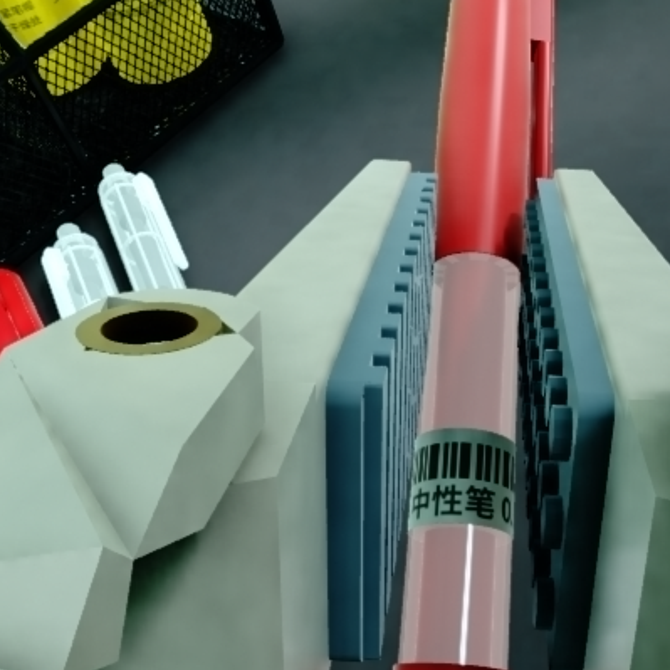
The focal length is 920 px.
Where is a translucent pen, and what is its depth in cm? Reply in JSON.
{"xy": [146, 264], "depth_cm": 21.7}
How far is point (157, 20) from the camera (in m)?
0.254
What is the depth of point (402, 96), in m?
0.261
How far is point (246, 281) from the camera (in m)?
0.226
